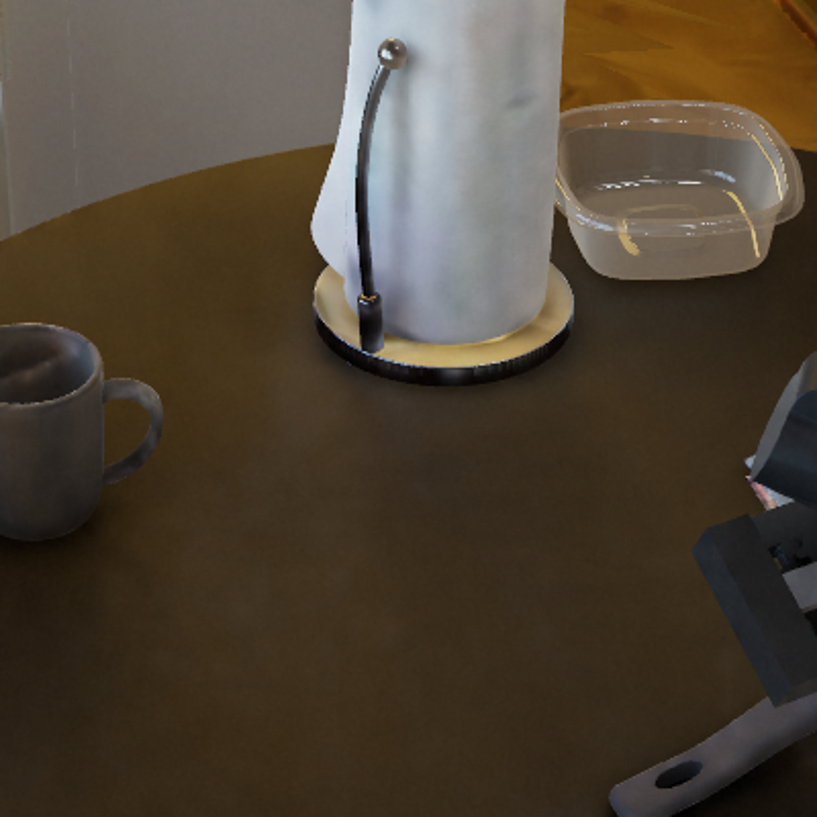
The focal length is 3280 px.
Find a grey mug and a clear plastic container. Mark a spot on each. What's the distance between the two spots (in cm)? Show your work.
Grey mug: pixel (56, 409), depth ≈ 188.4 cm
Clear plastic container: pixel (630, 215), depth ≈ 227.2 cm
Gap in the image plane ≈ 35.8 cm
Depth gap = 227.2 − 188.4 = 38.8 cm
Distance = √(gap in the image plane² + depth gap²) = √(35.8² + 38.8²) = 52.8 cm
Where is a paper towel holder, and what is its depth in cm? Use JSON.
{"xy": [509, 354], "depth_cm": 210.0}
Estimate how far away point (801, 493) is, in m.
1.57
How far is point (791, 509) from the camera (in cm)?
168.8
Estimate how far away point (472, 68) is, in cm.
199.2
